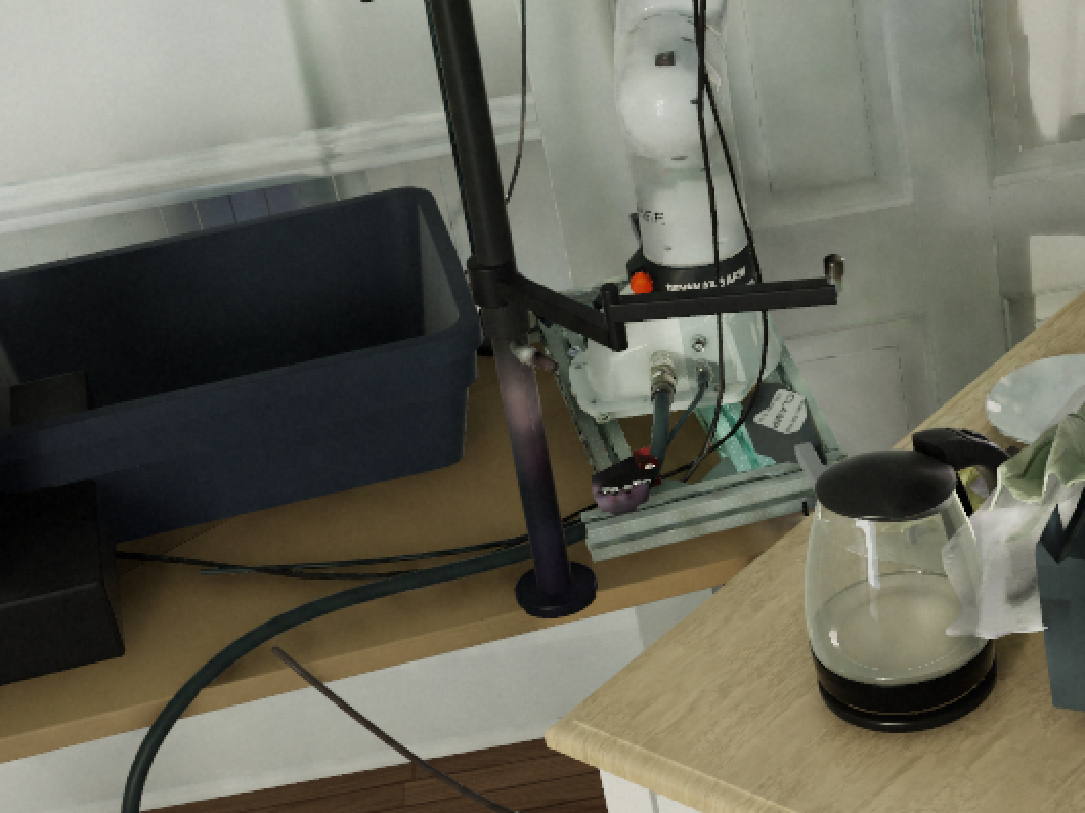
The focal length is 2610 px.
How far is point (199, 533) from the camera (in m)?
2.67
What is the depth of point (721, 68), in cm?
250.7
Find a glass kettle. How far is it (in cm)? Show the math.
Position in the image: (891, 594)
Edges: (891, 714), (914, 432)
Span in pixels = √((914 − 891)² + (714 − 432)²) = 283 px
Real span ≈ 23.2 cm
Depth = focal length × real span / span in pixels = 2610 × 23.2 / 283 = 214.0 cm
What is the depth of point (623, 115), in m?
2.48
